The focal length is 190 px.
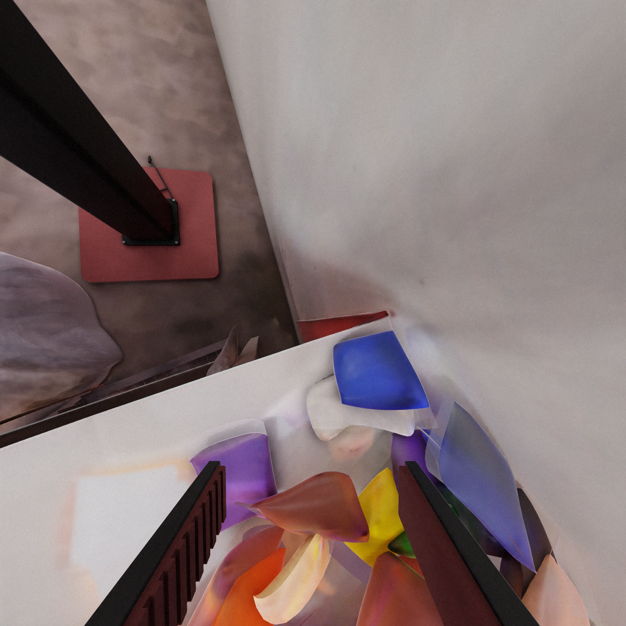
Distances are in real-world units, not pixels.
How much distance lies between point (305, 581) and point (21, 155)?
783mm

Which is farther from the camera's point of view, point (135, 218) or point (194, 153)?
point (194, 153)

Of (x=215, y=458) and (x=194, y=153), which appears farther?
(x=194, y=153)

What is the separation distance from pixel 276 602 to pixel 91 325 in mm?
994

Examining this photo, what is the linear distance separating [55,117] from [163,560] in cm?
65.5

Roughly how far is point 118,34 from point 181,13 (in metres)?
0.306

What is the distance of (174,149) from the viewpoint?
84.9 centimetres

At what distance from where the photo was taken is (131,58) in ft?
2.729

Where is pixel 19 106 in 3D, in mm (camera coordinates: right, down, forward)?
(-464, -326, 306)

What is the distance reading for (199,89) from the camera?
0.891 meters

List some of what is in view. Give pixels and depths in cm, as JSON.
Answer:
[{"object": "peach bag", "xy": [310, 570], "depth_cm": 10.8}, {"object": "blue bag", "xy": [371, 397], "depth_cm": 12.6}]

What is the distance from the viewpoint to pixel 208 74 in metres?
0.906

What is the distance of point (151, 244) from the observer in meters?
0.768

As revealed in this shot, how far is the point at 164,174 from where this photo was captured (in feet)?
2.647

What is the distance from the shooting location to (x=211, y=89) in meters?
0.904

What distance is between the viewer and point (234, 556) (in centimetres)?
10.9

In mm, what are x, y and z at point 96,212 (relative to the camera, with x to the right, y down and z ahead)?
(-641, -296, 574)
